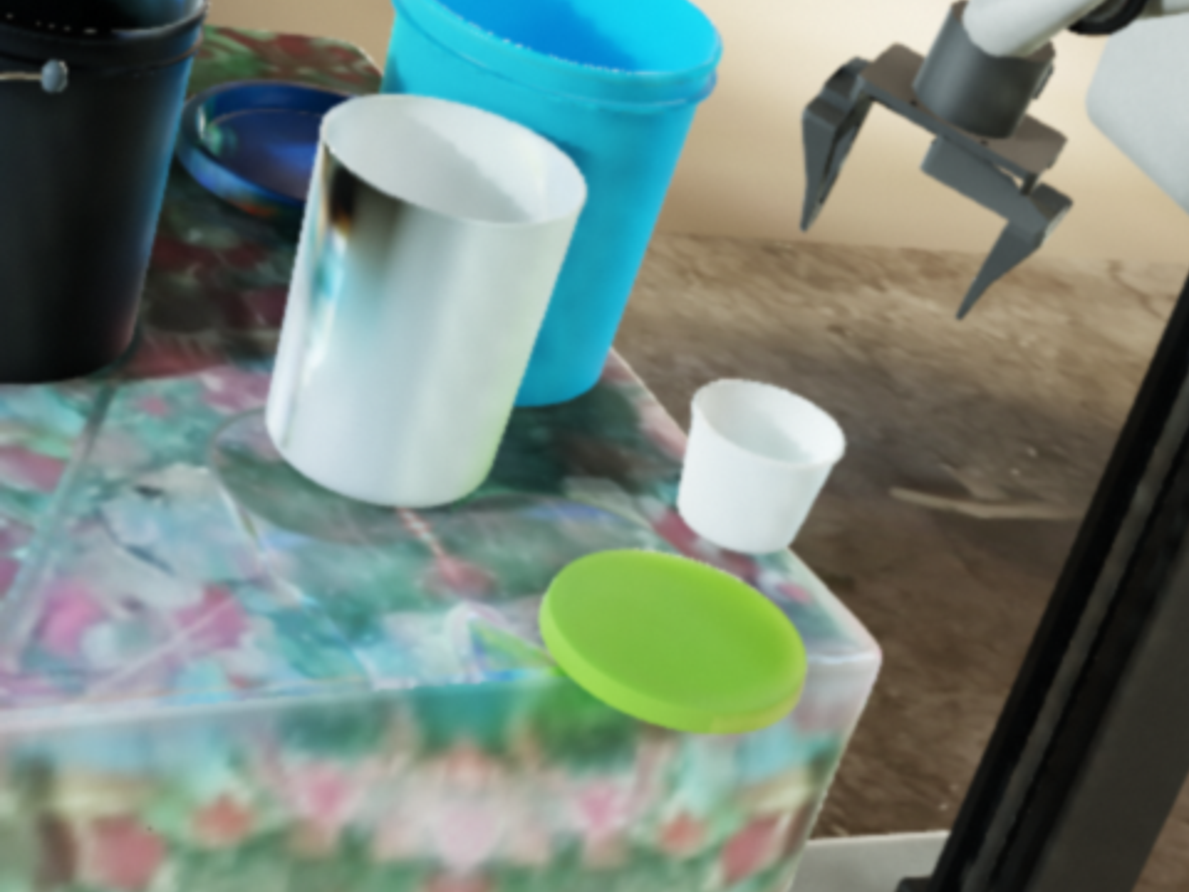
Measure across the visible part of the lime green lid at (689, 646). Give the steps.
Physical size ≈ 13.6 cm
Opposite edges: (543, 598), (805, 685)
Apparent size = √((805 - 543)² + (685 - 598)²) = 276 px
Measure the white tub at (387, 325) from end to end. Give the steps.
Physical size ≈ 21.3 cm
Opposite edges: (342, 495), (471, 106)
Apparent size = √((471 - 342)² + (495 - 106)²) = 410 px
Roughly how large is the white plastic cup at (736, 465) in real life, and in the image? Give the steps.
Physical size ≈ 7.5 cm
Opposite edges: (686, 458), (824, 478)
Apparent size = √((824 - 686)² + (478 - 458)²) = 139 px
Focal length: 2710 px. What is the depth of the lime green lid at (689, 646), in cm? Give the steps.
Depth = focal length × physical size / apparent size = 2710 × 13.6 / 276 = 133.5 cm
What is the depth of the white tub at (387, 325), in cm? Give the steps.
Depth = focal length × physical size / apparent size = 2710 × 21.3 / 410 = 140.8 cm
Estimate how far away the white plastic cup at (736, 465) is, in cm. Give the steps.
Depth = focal length × physical size / apparent size = 2710 × 7.5 / 139 = 146.2 cm
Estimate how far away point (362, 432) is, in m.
1.35
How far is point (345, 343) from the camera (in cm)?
133.2
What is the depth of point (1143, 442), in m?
1.87
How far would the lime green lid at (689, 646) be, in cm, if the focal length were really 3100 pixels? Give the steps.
Depth = focal length × physical size / apparent size = 3100 × 13.6 / 276 = 152.8 cm
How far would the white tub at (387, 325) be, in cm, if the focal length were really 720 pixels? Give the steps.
Depth = focal length × physical size / apparent size = 720 × 21.3 / 410 = 37.4 cm
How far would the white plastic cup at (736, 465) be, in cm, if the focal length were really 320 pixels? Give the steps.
Depth = focal length × physical size / apparent size = 320 × 7.5 / 139 = 17.3 cm
